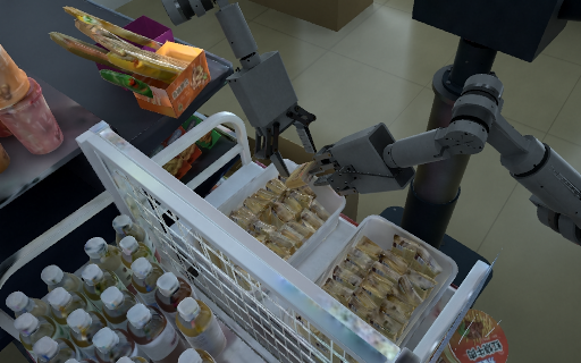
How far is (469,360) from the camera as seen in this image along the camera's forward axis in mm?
821

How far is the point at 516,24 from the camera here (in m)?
0.82

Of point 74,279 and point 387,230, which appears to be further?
point 387,230

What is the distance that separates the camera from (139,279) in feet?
2.54

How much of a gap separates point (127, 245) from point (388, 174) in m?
0.49

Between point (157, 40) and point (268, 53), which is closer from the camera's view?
point (268, 53)

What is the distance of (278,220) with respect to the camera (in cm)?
96.3

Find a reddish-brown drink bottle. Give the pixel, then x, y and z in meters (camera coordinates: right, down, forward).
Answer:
(162, 347), at (-0.224, 0.292, 0.759)

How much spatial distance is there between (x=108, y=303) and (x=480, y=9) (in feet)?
2.87

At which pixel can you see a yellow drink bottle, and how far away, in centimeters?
[193, 329], 72.0 centimeters

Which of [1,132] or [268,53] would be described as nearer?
[268,53]

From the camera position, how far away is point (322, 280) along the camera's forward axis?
2.827 ft

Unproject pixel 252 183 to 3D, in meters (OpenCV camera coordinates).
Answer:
(-0.088, 0.004, 1.006)

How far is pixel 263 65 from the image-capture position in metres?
0.71

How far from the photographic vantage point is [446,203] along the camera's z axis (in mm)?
1326

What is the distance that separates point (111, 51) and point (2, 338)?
599mm

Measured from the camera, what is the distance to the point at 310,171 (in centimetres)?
78.5

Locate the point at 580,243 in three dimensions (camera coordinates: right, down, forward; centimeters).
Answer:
(42.9, 9.2, 64.1)

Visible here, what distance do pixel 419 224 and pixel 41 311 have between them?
1.08m
